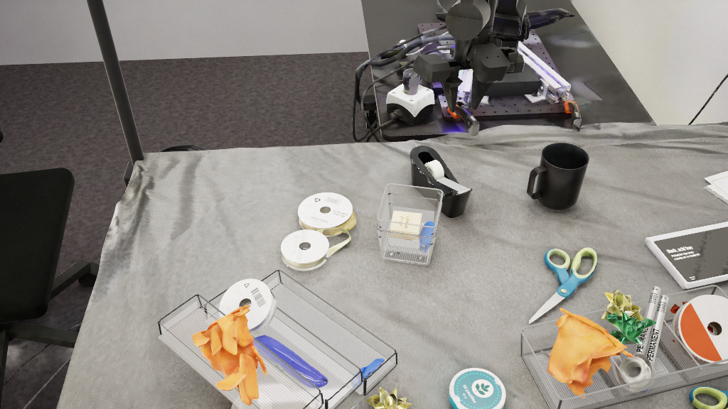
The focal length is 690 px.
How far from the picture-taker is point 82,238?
2282 millimetres

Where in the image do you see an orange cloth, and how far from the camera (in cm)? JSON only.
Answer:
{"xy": [586, 355], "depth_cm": 95.3}

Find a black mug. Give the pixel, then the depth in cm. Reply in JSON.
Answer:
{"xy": [557, 189], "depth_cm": 123.9}

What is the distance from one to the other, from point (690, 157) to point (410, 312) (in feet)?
2.364

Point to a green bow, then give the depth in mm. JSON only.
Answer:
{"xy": [628, 331], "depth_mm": 959}

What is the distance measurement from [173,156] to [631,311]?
92.0 centimetres

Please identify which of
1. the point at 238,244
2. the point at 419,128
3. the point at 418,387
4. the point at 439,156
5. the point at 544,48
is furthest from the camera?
the point at 544,48

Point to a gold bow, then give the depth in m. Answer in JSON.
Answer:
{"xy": [379, 400], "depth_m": 0.949}

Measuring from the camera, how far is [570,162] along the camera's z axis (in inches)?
50.56

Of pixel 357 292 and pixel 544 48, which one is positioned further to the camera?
pixel 544 48

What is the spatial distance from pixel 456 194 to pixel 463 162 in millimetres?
194

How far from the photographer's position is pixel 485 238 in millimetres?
1227

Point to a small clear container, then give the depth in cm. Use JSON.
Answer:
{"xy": [431, 197], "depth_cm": 118.3}

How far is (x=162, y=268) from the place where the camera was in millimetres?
1173

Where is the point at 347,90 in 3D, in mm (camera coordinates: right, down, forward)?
(-72, -495, 2989)

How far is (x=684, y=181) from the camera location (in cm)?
134.9

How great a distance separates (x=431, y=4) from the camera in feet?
6.440

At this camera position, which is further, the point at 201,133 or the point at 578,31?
the point at 201,133

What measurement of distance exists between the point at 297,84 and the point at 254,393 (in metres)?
2.302

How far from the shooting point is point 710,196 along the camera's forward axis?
1313 millimetres

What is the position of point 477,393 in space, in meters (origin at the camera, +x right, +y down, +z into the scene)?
(0.158, 0.262, 0.958)

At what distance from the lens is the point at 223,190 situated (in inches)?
52.44
